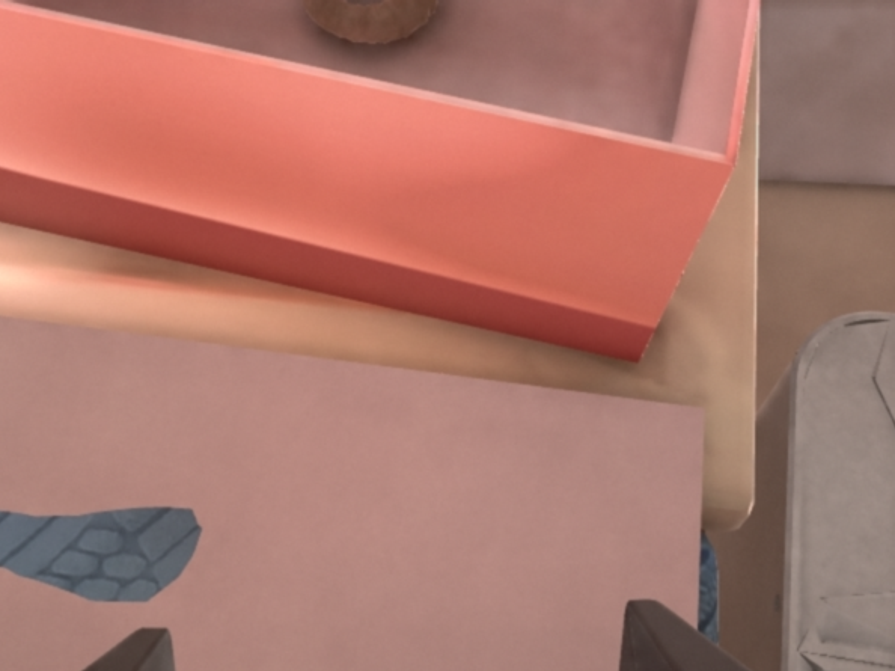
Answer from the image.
Q1. What's the distance from my viewpoint to point (208, 184)?
a) 0.612 meters b) 1.073 meters c) 0.199 meters d) 0.349 meters
A1. d

Q2. In the approach direction, what's the distance between the fingertips and point (398, 162)?
a) 0.220 meters b) 0.469 meters
A2. a

Q3. For alignment with point (208, 184), what lateral step should the arm take?
a) 0.062 meters to the right b) 0.062 meters to the left
A3. b

Q4. Is the arm lined up on point (398, 162), give or take 0.024 meters?
a) Yes b) No
A4. a

